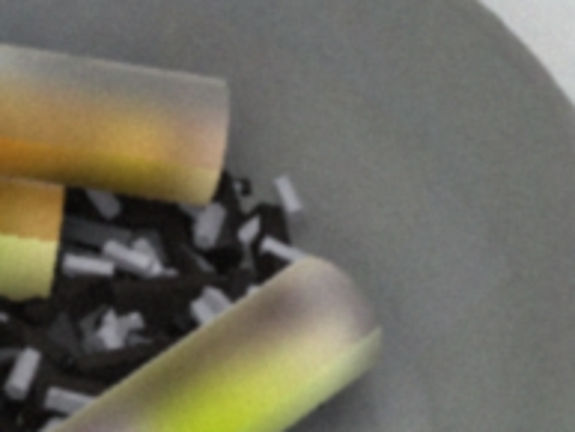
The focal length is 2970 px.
Query: i need the depth for the surface at (344, 305)
Answer in millimetres.
Result: The surface at (344, 305) sits about 232 millimeters away.
Query: i need the depth for the surface at (504, 84)
Answer in millimetres.
Result: The surface at (504, 84) sits about 238 millimeters away.
Query: i need the depth for the surface at (22, 46)
Answer in millimetres.
Result: The surface at (22, 46) sits about 255 millimeters away.
Query: i need the depth for the surface at (177, 379)
Answer in millimetres.
Result: The surface at (177, 379) sits about 225 millimeters away.
Query: i need the depth for the surface at (293, 308)
Answer in millimetres.
Result: The surface at (293, 308) sits about 231 millimeters away.
Query: i need the depth for the surface at (183, 207)
Answer in millimetres.
Result: The surface at (183, 207) sits about 250 millimeters away.
